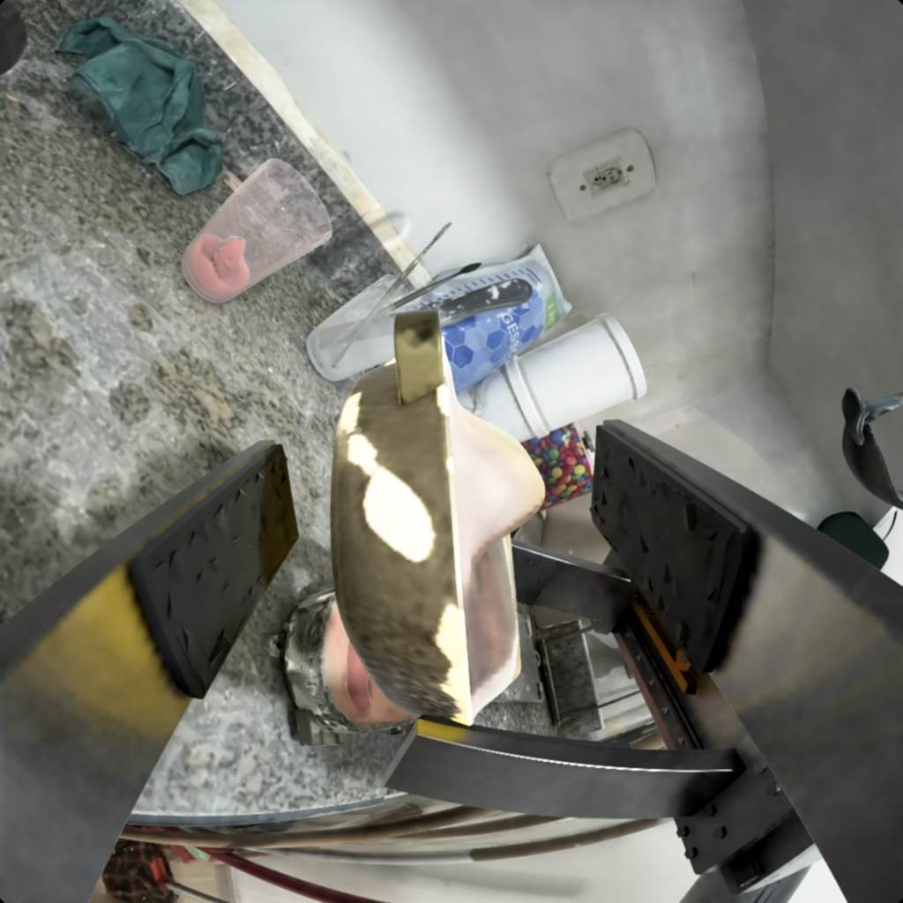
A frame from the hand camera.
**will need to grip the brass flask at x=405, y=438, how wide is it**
2.8 cm

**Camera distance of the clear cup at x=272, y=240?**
22.8 cm

